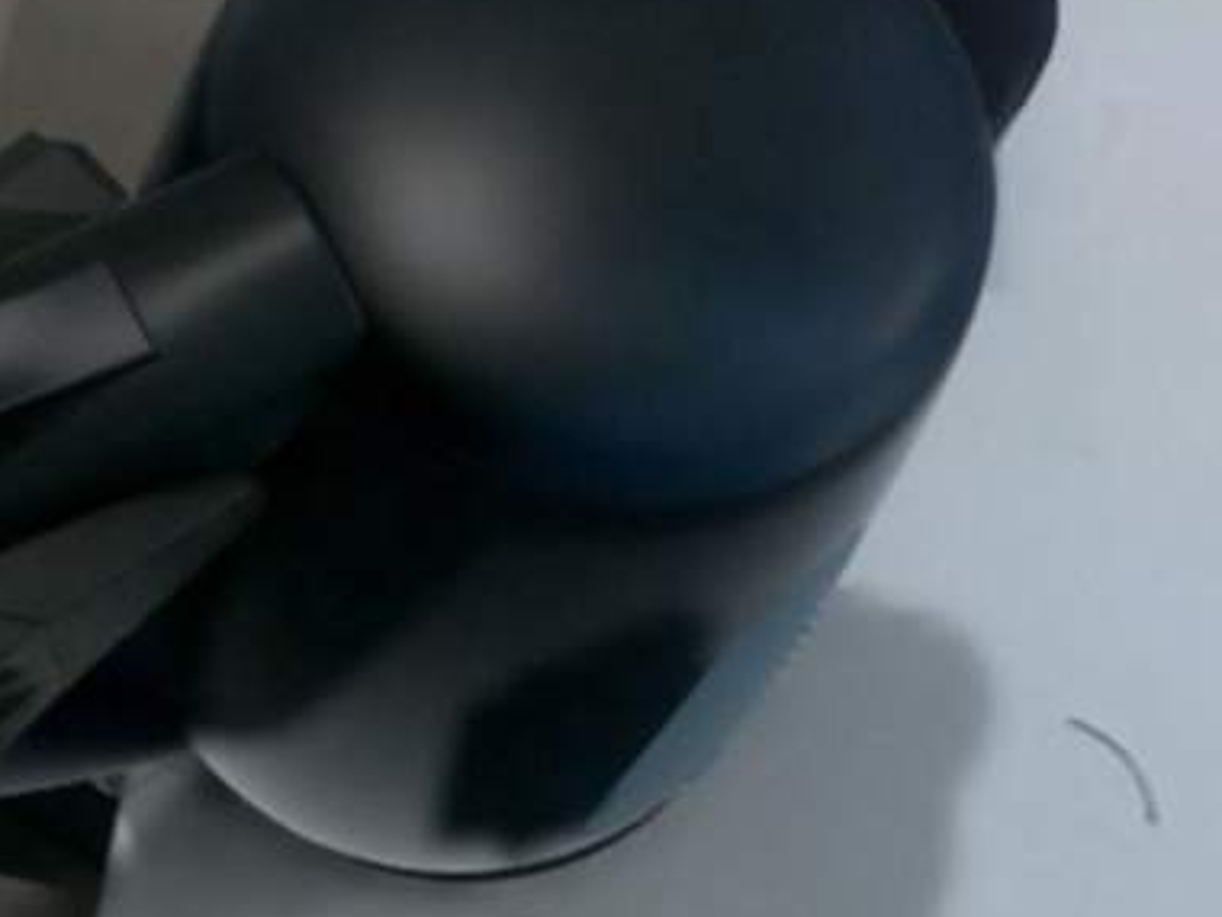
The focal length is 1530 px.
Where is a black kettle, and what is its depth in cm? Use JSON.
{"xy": [506, 156], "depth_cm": 19.9}
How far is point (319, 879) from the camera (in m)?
0.39
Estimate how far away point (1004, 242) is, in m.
0.48
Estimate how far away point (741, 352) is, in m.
0.20
